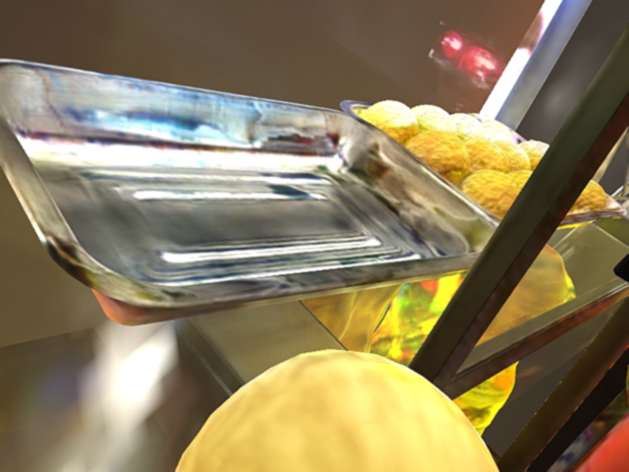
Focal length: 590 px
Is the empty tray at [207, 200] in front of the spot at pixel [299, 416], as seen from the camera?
no
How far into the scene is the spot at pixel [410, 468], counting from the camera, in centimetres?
7.4 centimetres
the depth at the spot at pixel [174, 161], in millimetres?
367 millimetres
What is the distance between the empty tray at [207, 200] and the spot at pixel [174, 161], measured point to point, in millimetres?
42 millimetres
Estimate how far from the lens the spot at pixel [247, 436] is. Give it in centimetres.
8.1 centimetres
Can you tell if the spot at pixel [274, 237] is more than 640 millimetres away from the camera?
no
